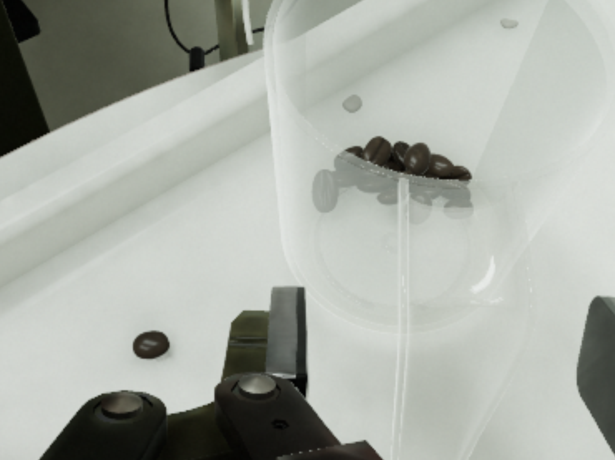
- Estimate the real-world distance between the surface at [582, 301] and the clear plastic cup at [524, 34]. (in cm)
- Around 8.4 centimetres.
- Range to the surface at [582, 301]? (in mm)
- About 263 millimetres.
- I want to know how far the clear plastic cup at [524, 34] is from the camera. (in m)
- About 0.232 metres.
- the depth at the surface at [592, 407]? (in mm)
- Depth: 161 millimetres.
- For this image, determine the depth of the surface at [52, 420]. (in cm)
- Approximately 23.7 centimetres.
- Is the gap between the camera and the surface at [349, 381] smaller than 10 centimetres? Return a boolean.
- False
